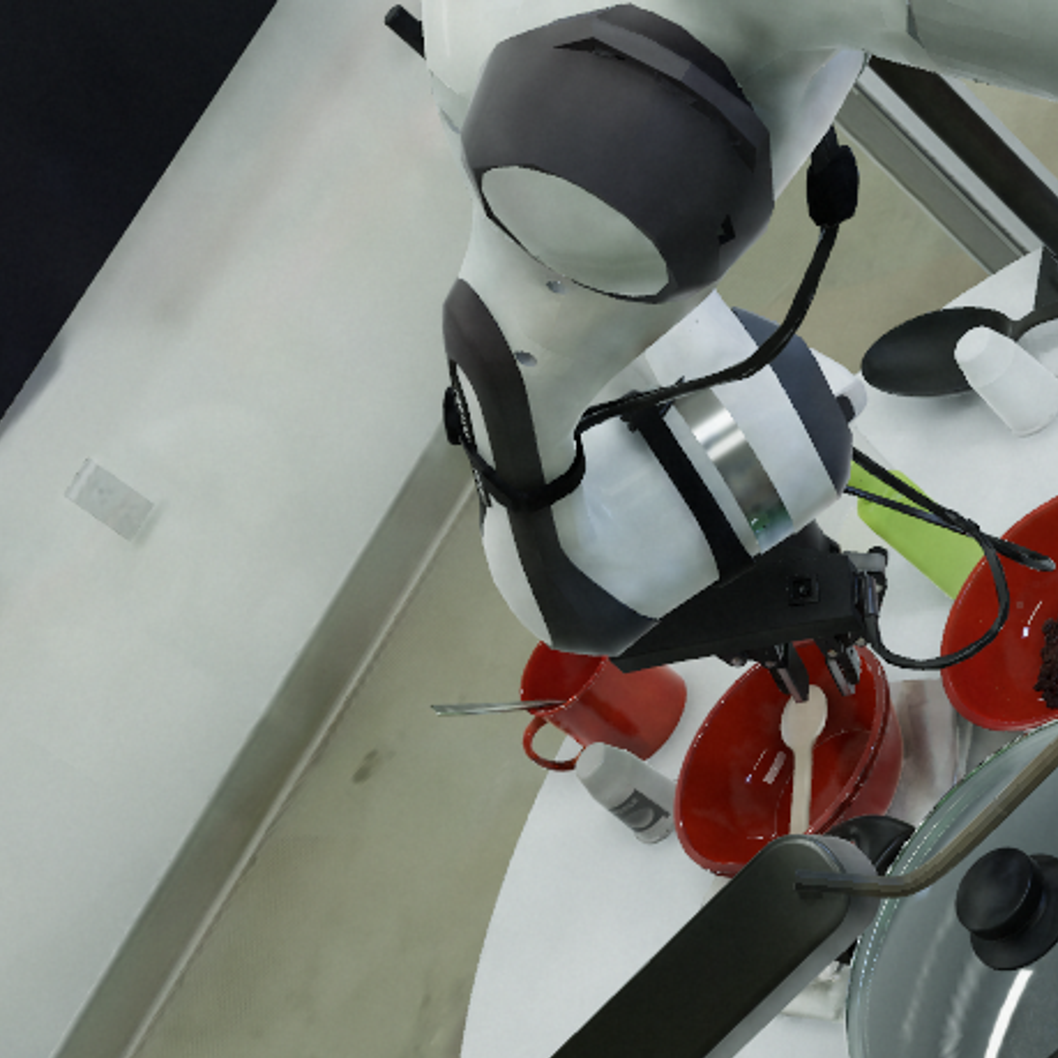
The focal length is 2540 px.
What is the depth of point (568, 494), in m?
1.102
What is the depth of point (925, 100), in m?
1.573
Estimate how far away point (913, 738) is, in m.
1.513
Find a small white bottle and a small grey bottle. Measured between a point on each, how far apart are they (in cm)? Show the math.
Small white bottle: pixel (1036, 390), depth ≈ 159.4 cm
Small grey bottle: pixel (621, 773), depth ≈ 162.1 cm
Gap in the image plane ≈ 35.6 cm
Depth gap = 162.1 - 159.4 = 2.7 cm
Distance = √(gap in the image plane² + depth gap²) = √(35.6² + 2.7²) = 35.7 cm
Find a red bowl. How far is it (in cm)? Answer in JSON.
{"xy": [867, 796], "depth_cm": 145.5}
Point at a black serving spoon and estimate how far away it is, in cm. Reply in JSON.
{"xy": [904, 353], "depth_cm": 171.5}
